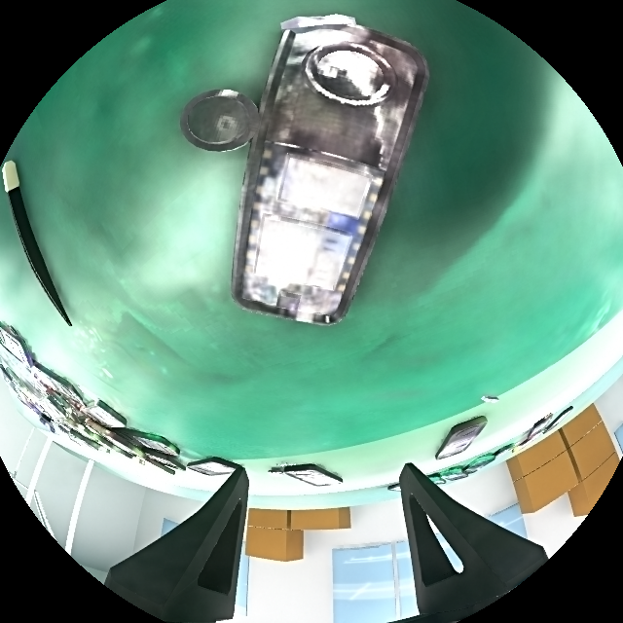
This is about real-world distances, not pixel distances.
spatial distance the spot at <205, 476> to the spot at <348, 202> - 49.9cm.
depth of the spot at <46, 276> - 8.3cm.
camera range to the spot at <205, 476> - 34.7cm.
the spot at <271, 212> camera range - 7.2cm.
